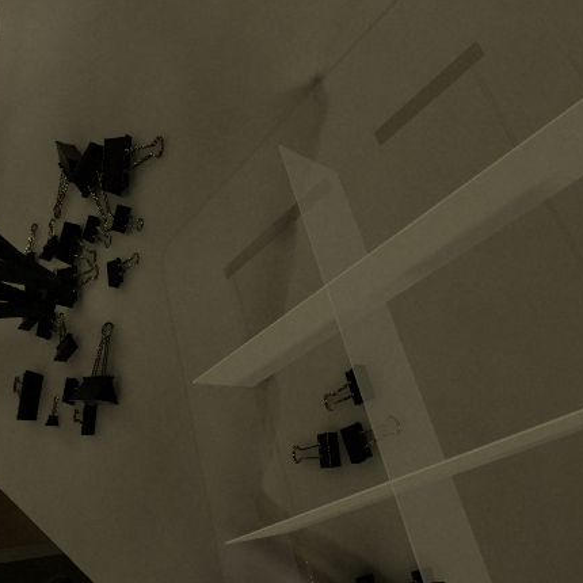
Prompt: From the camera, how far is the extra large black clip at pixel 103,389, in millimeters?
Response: 498 millimeters

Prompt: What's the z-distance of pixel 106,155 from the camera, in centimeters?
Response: 53.7 centimeters

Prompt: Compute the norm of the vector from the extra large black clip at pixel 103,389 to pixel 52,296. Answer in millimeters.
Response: 161 millimeters

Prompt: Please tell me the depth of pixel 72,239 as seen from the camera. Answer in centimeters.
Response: 58.9 centimeters

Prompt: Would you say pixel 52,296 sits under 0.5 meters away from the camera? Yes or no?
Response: Yes

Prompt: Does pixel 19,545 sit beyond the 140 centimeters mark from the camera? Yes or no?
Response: No

